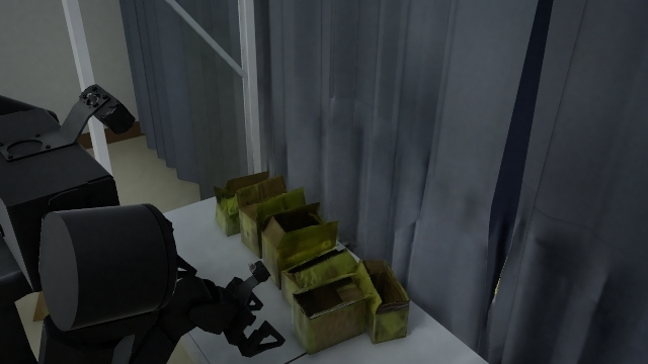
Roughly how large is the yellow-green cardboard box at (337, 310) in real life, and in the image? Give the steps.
Actual size ≈ 17.2 cm
Edges: (292, 326), (365, 301)
Size in the image = √((365 − 292)² + (326 − 301)²) = 77 px
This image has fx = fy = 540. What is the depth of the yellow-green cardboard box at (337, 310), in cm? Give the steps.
Distance from the camera = focal length × actual size / size in the image = 540 × 17.2 / 77 = 120.6 cm
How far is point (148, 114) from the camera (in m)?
2.82
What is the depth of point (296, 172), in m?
1.69
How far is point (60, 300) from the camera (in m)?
0.54
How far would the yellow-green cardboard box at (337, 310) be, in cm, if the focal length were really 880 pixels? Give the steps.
Distance from the camera = focal length × actual size / size in the image = 880 × 17.2 / 77 = 196.6 cm
